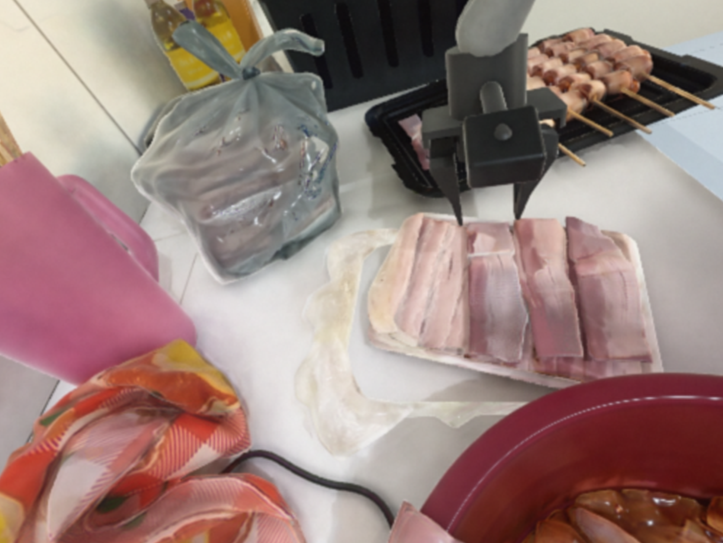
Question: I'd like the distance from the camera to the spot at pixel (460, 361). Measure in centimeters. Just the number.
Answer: 28.5

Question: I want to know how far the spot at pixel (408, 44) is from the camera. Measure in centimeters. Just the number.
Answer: 61.5

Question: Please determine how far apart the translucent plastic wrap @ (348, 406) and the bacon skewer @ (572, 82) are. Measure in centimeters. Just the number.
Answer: 50.2

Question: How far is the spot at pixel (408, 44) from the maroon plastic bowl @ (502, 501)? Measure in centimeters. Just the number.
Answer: 66.5

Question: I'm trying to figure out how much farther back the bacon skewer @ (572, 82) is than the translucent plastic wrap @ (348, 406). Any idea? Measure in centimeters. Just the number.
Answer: 20.1

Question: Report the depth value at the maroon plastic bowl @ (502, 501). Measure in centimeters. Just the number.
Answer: 18.9

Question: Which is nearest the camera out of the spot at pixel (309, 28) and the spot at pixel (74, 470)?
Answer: spot at pixel (74, 470)

